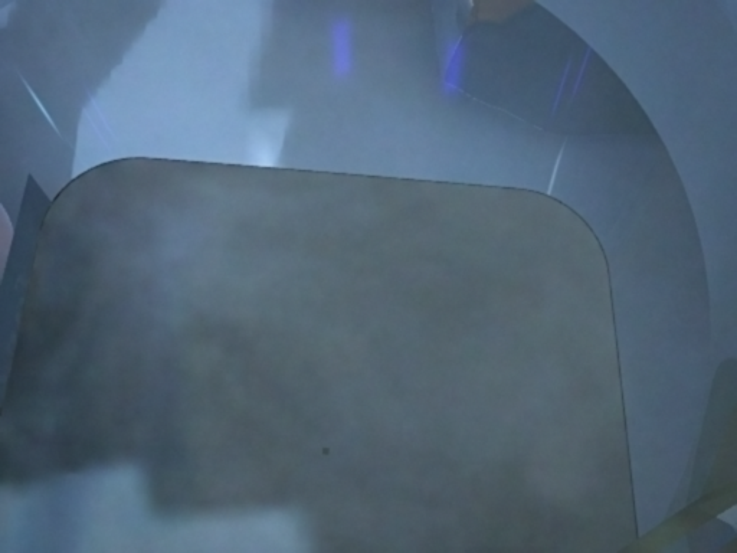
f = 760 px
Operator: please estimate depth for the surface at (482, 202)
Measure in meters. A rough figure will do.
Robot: 0.11 m
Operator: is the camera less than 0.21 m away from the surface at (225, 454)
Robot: yes
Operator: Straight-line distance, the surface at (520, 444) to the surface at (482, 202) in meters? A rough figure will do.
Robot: 0.03 m
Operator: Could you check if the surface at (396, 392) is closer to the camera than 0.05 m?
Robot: no
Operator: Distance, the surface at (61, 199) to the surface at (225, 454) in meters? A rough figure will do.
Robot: 0.04 m
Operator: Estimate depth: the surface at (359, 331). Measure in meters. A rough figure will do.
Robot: 0.10 m
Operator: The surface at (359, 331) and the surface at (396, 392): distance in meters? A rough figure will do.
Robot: 0.01 m
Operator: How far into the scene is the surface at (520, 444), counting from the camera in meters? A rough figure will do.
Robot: 0.09 m
